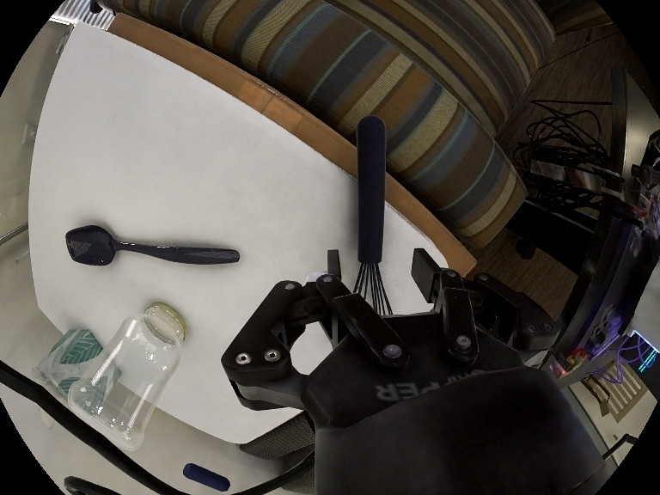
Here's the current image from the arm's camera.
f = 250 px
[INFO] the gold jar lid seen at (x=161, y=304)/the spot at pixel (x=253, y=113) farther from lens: The gold jar lid seen at (x=161, y=304)
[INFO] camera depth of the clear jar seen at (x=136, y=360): 17.1 cm
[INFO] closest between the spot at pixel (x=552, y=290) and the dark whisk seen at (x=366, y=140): The dark whisk seen at (x=366, y=140)
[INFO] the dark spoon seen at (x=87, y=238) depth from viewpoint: 21.0 cm
